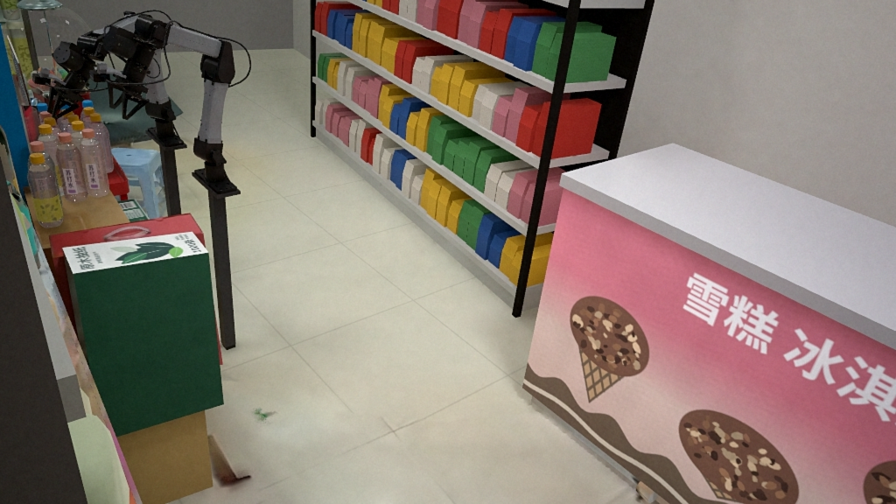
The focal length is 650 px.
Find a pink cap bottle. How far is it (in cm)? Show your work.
Location: (66, 162)
Edge pixels: (65, 142), (77, 202)
Apparent span = sqrt((77 - 65)**2 + (202 - 142)**2) = 61 px
Physical span ~ 17.4 cm
Depth = focal length * physical span / apparent span = 650 * 17.4 / 61 = 185.4 cm
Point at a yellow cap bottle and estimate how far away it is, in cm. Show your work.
Location: (48, 215)
Edge pixels: (38, 164), (51, 227)
Apparent span = sqrt((51 - 38)**2 + (227 - 164)**2) = 64 px
Physical span ~ 17.3 cm
Depth = focal length * physical span / apparent span = 650 * 17.3 / 64 = 175.7 cm
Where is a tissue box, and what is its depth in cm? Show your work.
Location: (163, 374)
Edge pixels: (133, 238), (165, 421)
Apparent span = sqrt((165 - 133)**2 + (421 - 238)**2) = 186 px
Physical span ~ 48.2 cm
Depth = focal length * physical span / apparent span = 650 * 48.2 / 186 = 168.4 cm
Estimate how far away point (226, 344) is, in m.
2.490
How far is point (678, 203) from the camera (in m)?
1.874
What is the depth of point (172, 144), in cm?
240.5
